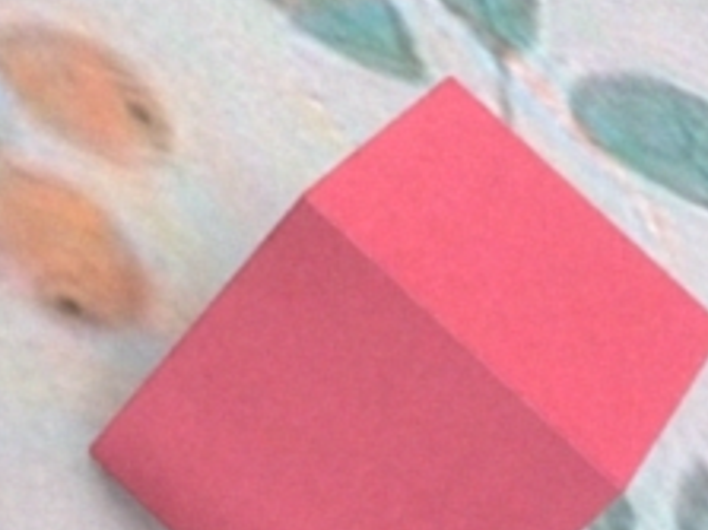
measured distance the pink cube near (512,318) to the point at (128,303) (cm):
4.7
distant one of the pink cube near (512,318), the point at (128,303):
point at (128,303)
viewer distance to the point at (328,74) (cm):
27.1
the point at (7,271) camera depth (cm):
20.6
